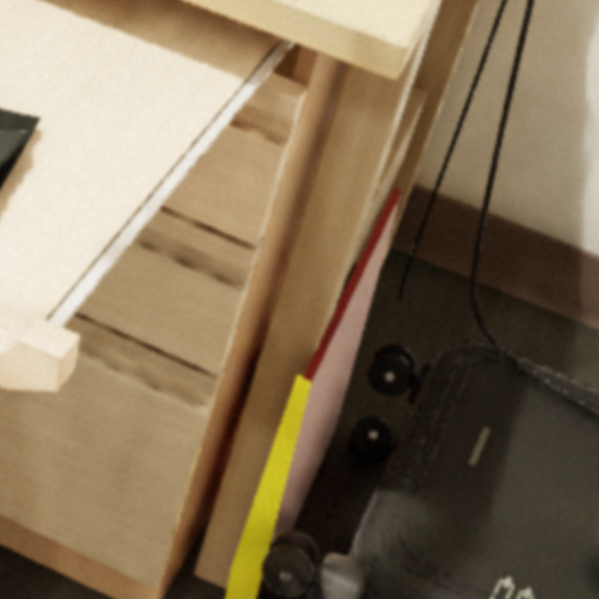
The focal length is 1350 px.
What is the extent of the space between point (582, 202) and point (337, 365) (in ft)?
1.88

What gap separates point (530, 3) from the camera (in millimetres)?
1184

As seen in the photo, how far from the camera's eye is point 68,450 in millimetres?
1226

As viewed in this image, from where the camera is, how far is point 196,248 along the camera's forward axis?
1.03m

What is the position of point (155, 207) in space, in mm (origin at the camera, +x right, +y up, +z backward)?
(-81, 52, -756)

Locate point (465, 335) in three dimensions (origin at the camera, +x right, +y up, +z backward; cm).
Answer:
(22.0, -4.7, -179.8)

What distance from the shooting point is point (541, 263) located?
1845mm

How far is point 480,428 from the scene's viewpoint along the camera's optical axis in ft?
4.47

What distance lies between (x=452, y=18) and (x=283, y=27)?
812 mm

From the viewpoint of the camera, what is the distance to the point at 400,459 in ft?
4.31

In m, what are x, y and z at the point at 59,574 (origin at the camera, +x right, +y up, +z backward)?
(-0.244, -0.279, -1.383)

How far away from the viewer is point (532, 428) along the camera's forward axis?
1381 mm

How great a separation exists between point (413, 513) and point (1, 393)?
15.46 inches

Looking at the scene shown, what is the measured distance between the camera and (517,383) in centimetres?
142.6

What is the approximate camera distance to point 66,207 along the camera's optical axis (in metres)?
0.73
